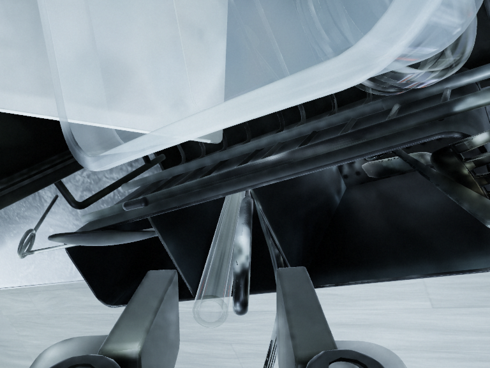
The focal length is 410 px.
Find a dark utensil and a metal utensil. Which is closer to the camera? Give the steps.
Dark utensil: at (78, 237), depth ≈ 23.0 cm
Metal utensil: at (242, 264), depth ≈ 9.6 cm
Depths: 9.6 < 23.0
Answer: metal utensil
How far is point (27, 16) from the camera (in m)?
0.197
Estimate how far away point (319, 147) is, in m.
0.179
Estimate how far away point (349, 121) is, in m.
0.207
